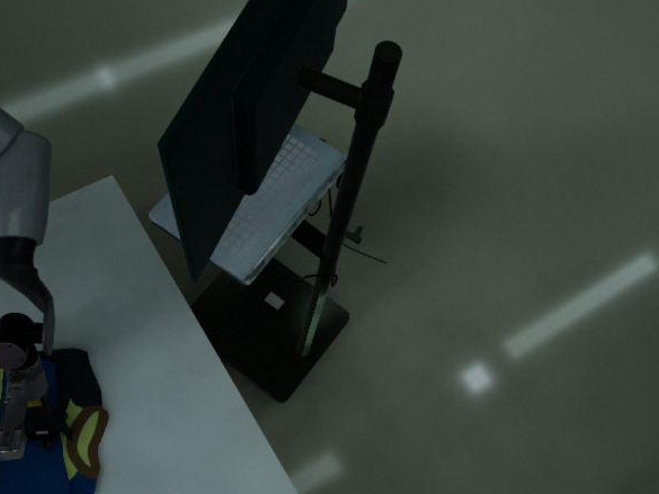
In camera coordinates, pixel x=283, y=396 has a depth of 2016 millimeters.
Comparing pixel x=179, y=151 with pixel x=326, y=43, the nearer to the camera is pixel x=179, y=151.
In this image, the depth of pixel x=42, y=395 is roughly 1188 millimeters.
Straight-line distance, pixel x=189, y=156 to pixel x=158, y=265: 730 millimeters.
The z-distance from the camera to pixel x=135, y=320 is 1412 millimeters.
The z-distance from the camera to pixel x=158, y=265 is 1468 millimeters.
